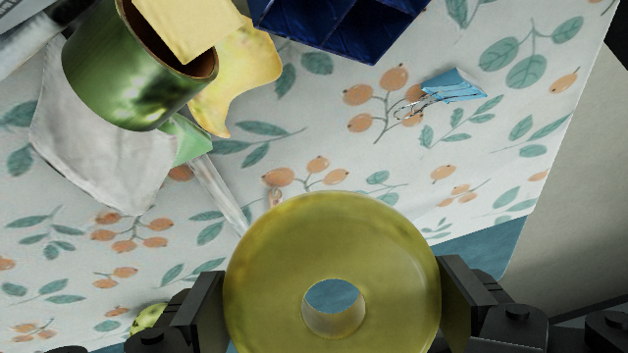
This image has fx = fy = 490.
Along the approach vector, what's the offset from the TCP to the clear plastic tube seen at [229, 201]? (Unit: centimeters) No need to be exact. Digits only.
24
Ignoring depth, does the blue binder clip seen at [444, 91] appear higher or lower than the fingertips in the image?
higher
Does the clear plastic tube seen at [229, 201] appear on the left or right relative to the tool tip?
left
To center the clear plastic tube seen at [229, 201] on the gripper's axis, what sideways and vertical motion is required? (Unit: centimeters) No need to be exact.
7 left, 3 down
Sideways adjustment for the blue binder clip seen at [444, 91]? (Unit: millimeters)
85 right
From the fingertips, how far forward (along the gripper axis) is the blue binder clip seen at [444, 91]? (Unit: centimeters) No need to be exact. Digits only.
21
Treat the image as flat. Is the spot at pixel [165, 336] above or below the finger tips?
below
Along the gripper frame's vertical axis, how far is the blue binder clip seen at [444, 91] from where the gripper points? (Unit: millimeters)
57 up
